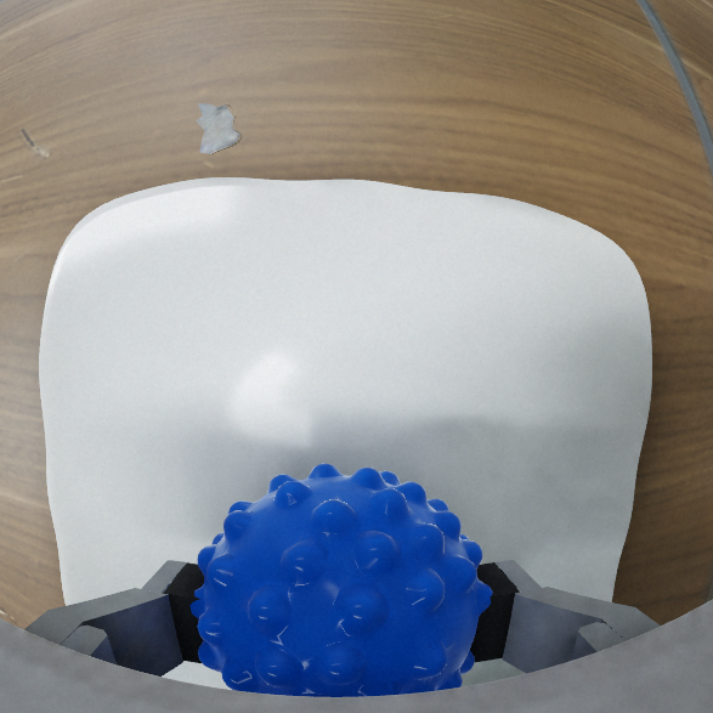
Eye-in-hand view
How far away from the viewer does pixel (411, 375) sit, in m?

0.121 m.

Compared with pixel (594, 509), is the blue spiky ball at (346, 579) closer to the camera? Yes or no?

Yes.

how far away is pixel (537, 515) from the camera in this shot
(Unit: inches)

Around 4.7 in.

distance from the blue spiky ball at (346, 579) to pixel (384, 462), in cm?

Around 7.0 cm, point to point.

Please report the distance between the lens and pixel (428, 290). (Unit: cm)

About 11.7 cm.

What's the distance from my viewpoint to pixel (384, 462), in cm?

Estimated at 12.1 cm.

